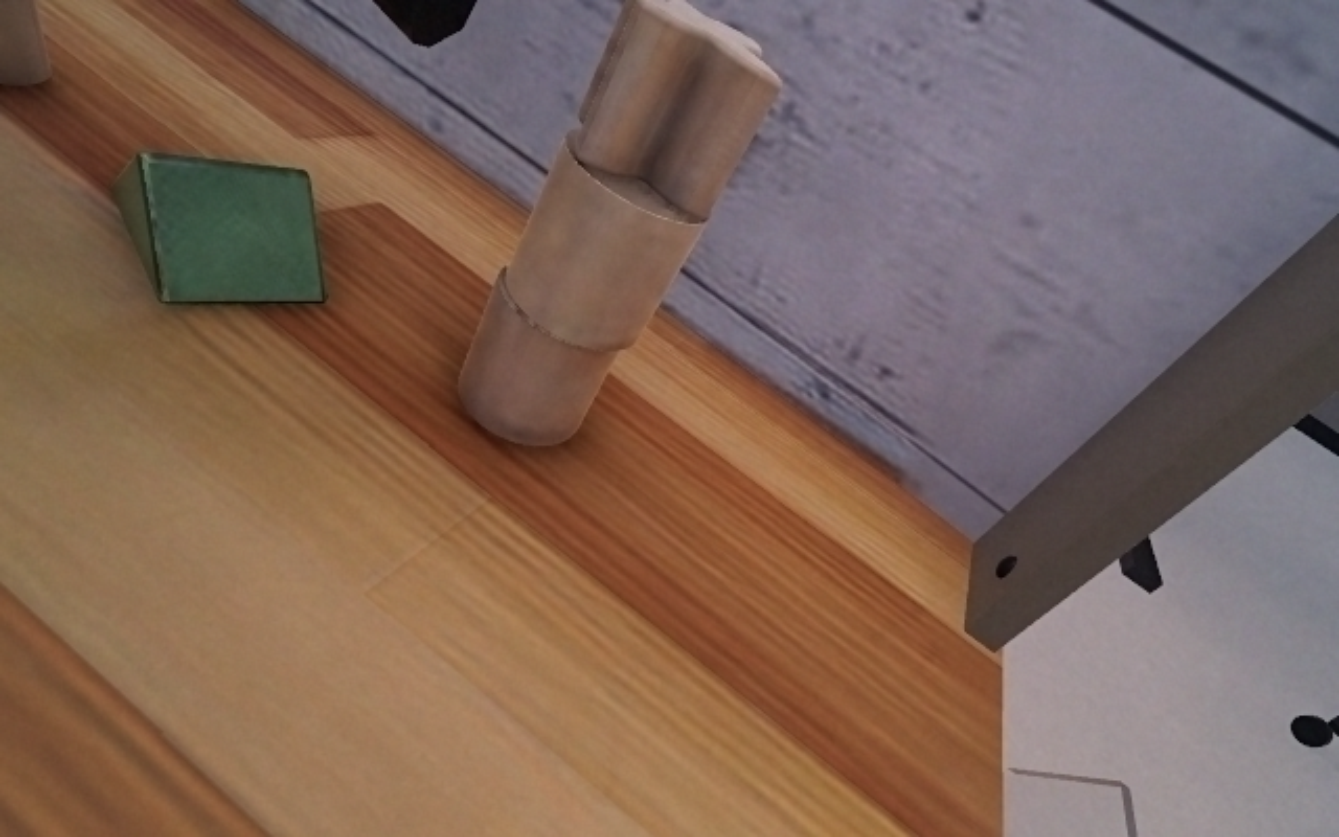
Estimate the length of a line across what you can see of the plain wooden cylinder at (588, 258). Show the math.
Physical size: about 3.1 cm
Opposite edges: (546, 330), (637, 177)
Apparent size = sqrt((637 - 546)^2 + (330 - 177)^2) = 178 px
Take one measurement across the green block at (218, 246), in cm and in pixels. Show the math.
Physical size: about 2.8 cm
Opposite edges: (218, 159), (218, 303)
Apparent size = 303 - 159 = 144 px
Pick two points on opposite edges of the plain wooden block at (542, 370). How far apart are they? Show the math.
Physical size: about 2.7 cm
Opposite edges: (475, 335), (593, 398)
Apparent size = sqrt((593 - 475)^2 + (398 - 335)^2) = 134 px
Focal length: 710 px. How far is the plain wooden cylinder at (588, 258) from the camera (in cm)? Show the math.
Depth = focal length * physical size / apparent size = 710 * 3.1 / 178 = 12.4 cm
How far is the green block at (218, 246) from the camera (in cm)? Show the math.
Depth = focal length * physical size / apparent size = 710 * 2.8 / 144 = 13.8 cm
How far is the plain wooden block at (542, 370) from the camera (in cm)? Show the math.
Depth = focal length * physical size / apparent size = 710 * 2.7 / 134 = 14.3 cm
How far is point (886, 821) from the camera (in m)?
0.121
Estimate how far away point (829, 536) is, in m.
0.176
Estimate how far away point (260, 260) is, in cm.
14.3
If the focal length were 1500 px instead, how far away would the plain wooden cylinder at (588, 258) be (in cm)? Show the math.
Depth = focal length * physical size / apparent size = 1500 * 3.1 / 178 = 26.1 cm
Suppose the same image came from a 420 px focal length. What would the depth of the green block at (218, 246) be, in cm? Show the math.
Depth = focal length * physical size / apparent size = 420 * 2.8 / 144 = 8.2 cm
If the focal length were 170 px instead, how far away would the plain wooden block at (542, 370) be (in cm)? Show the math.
Depth = focal length * physical size / apparent size = 170 * 2.7 / 134 = 3.4 cm
